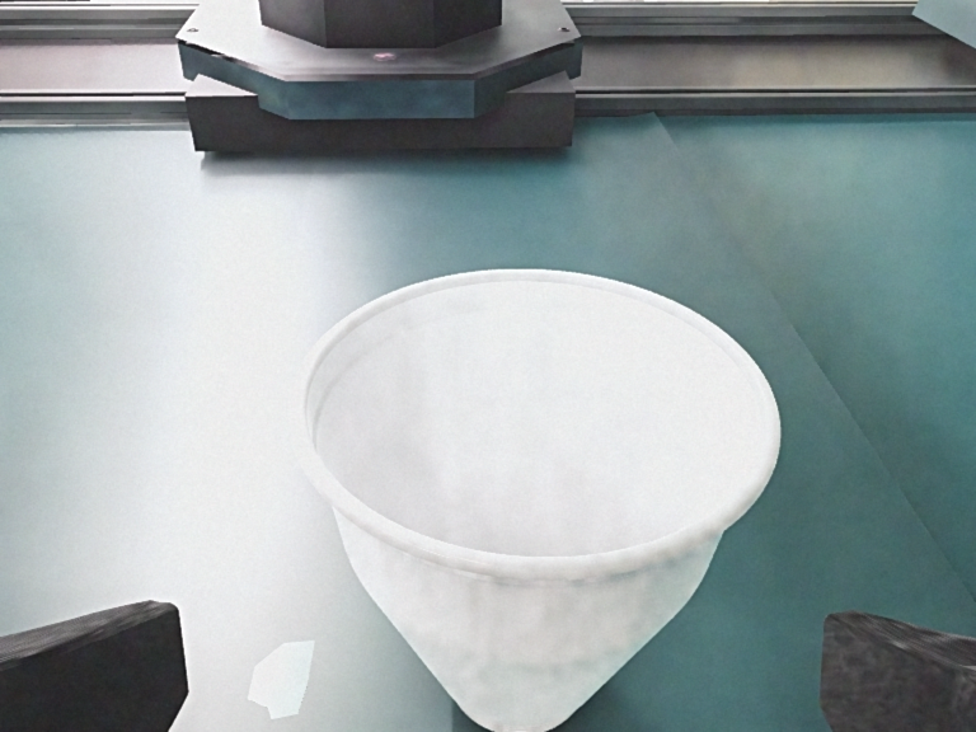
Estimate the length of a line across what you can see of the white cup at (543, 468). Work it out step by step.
Physical span ≈ 7.8 cm
Opposite edges: (380, 298), (679, 610)
Apparent span = √((679 - 380)² + (610 - 298)²) = 432 px
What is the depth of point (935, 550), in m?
0.221
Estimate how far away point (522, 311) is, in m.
0.179
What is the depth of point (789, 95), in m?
0.478
